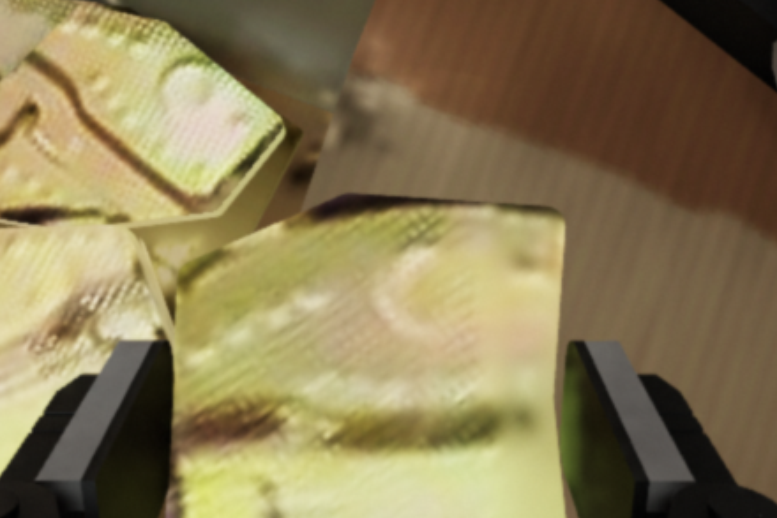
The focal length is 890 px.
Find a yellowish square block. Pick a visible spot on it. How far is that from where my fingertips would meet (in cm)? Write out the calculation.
Where the fingertips would meet: at (369, 402), depth ≈ 13.4 cm
Yellowish square block: at (364, 423), depth ≈ 13.4 cm
Forward = object depth - fingertip depth = 13.4 - 13.4 = 0.0 cm
Right of the fingertips ≈ -0.1 cm
Down from the fingertips ≈ 0.3 cm
Straight-line distance = √(forward² + right² + down²) = √(0.0² + (-0.1)² + 0.3²) = 0.3 cm
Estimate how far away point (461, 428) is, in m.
0.133
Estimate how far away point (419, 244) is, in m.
0.140
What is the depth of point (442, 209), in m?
0.141
